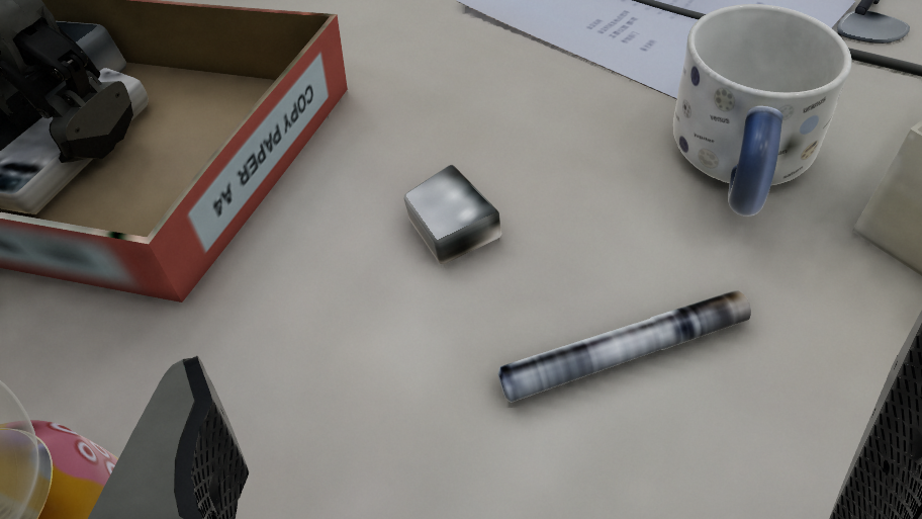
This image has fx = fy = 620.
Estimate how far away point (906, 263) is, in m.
0.370
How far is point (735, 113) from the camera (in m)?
0.373
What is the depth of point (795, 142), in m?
0.380
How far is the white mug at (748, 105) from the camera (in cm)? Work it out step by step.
Physical size ~ 12.1 cm
Endpoints: (720, 179), (786, 8)
Size in the image = sqrt((786 - 720)**2 + (179 - 8)**2) = 183 px
Distance = focal length * physical size / size in the image = 620 * 12.1 / 183 = 41.0 cm
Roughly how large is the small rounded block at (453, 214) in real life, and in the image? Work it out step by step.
Physical size ~ 5.8 cm
Endpoints: (429, 178), (476, 248)
Size in the image = sqrt((476 - 429)**2 + (248 - 178)**2) = 84 px
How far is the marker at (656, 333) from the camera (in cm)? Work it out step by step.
Physical size ~ 14.2 cm
Endpoints: (500, 386), (748, 303)
Size in the image = sqrt((748 - 500)**2 + (386 - 303)**2) = 262 px
Distance = focal length * physical size / size in the image = 620 * 14.2 / 262 = 33.6 cm
